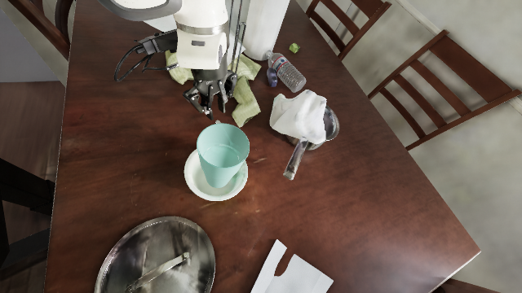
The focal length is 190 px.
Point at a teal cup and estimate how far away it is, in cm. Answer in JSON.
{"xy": [218, 163], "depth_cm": 45.1}
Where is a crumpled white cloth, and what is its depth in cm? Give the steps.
Position in the image: (304, 123)
Opposite edges: (270, 115), (322, 117)
Span in pixels = √((322 - 270)² + (117 - 115)²) = 52 px
Actual span ≈ 14.3 cm
Depth = focal length × actual span / span in pixels = 190 × 14.3 / 52 = 52.2 cm
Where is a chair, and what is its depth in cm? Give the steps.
Position in the image: (445, 49)
Opposite edges: (414, 52), (464, 121)
Span in pixels = √((464 - 414)² + (121 - 52)²) = 85 px
Actual span ≈ 41.2 cm
Depth = focal length × actual span / span in pixels = 190 × 41.2 / 85 = 92.1 cm
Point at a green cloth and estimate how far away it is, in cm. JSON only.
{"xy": [242, 88], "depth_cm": 56.6}
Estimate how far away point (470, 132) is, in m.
0.93
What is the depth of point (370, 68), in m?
1.34
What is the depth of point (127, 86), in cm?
51.9
